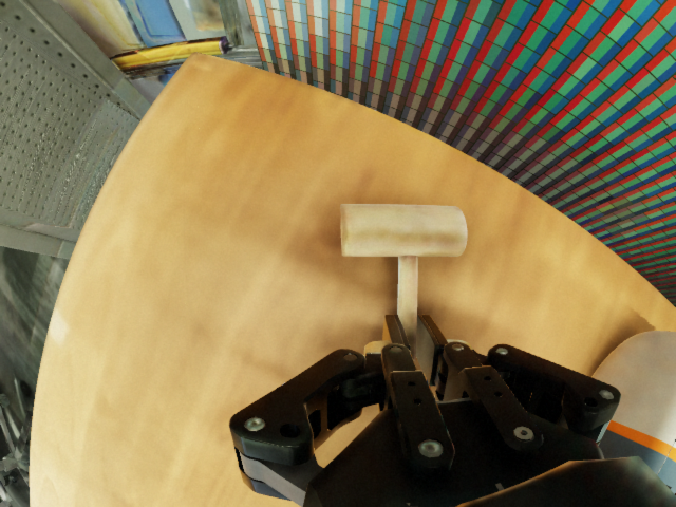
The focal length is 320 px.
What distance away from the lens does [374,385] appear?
4.36 inches

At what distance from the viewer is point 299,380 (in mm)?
96

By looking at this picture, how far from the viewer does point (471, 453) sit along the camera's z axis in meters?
0.064

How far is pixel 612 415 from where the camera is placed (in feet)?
0.220

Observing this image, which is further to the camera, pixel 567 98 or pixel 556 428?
pixel 567 98

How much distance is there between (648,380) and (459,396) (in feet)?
0.476

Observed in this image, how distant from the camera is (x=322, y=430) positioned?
9.6 cm

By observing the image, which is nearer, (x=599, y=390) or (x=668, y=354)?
(x=599, y=390)

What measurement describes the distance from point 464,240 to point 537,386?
79 mm

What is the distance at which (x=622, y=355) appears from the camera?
0.145m

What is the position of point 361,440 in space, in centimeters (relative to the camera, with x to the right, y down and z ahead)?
(0.6, 5.0, 7.3)

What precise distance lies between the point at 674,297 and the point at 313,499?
47.41 inches

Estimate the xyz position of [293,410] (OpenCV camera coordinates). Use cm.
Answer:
(-1.3, 4.4, 8.1)

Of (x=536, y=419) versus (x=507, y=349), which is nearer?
(x=536, y=419)

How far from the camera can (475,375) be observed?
3.53 inches

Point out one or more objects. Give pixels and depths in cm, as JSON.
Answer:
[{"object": "wooden mallet", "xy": [420, 231], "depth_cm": 14.8}]

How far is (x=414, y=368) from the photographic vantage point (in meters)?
0.103
